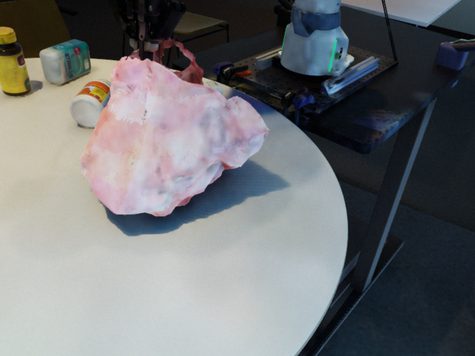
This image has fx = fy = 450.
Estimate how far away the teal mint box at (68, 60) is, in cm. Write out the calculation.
Actual size ~ 9.7 cm
Edge pixels: (42, 69), (89, 54)
Size in pixels = sqrt((89 - 42)**2 + (69 - 54)**2) = 49 px
Distance from the camera = focal length * actual size / size in pixels = 450 * 9.7 / 49 = 89.1 cm
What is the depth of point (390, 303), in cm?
198.0
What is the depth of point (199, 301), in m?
0.506
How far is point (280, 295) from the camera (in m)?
0.525
